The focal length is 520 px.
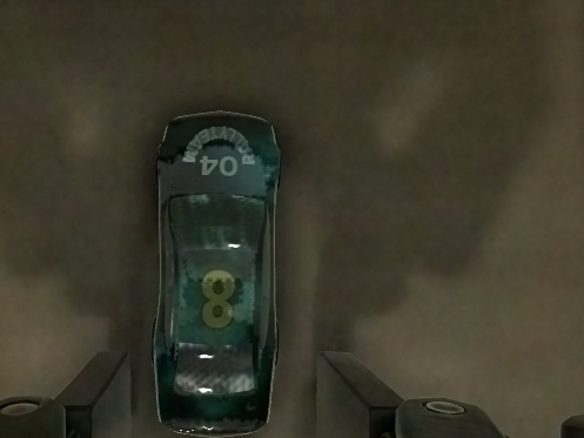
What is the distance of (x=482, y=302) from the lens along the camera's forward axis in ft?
0.42

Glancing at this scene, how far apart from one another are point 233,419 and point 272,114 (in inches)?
2.81

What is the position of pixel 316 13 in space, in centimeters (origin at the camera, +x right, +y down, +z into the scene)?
(0.5, -5.0, 13.5)

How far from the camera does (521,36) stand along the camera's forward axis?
0.14 meters

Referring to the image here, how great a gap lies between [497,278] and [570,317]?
0.062ft

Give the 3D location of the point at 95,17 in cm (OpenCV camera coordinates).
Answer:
(-4.9, -4.9, 12.7)

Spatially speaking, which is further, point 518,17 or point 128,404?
point 518,17

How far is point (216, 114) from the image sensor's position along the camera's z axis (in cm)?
11.6

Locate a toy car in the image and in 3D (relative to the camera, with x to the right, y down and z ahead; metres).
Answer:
(215, 300), at (-0.015, 0.016, 0.100)

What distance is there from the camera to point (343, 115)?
5.19 inches

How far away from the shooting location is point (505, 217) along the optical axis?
13.4cm

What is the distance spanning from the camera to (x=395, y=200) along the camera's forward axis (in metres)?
0.13

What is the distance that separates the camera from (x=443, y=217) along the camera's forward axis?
13.1cm

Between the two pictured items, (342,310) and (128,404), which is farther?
(342,310)

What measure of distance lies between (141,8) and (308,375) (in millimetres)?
97

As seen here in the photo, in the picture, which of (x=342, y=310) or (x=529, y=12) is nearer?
(x=342, y=310)

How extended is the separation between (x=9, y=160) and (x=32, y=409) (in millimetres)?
76

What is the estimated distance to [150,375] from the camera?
4.49 inches
